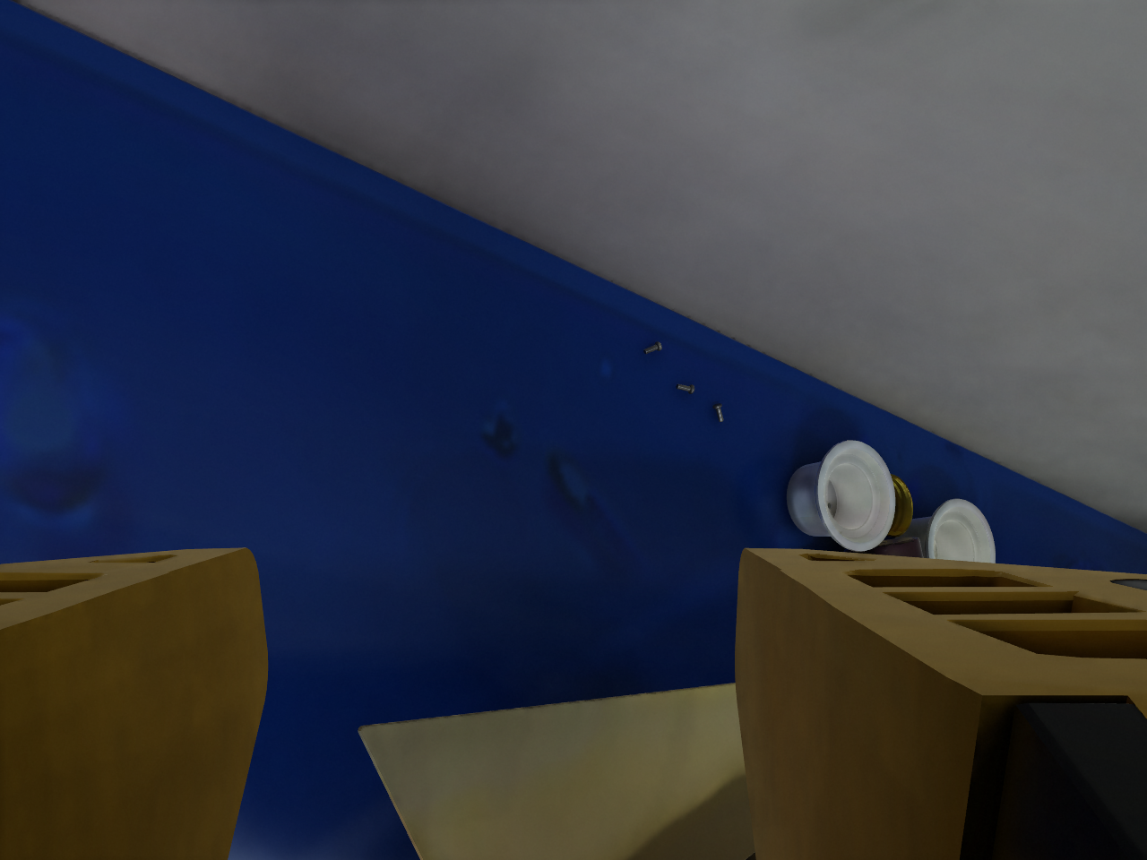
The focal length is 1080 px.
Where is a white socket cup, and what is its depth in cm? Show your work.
Location: (857, 483)
Edge pixels: (801, 530), (889, 473)
Span in the image = sqrt((889 - 801)^2 + (530 - 473)^2) = 105 px
Actual span: about 4.7 cm
Distance = focal length * actual span / span in the image = 1080 * 4.7 / 105 = 48.3 cm
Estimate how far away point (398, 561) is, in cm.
38.1
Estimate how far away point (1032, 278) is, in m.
0.383
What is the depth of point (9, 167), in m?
0.329
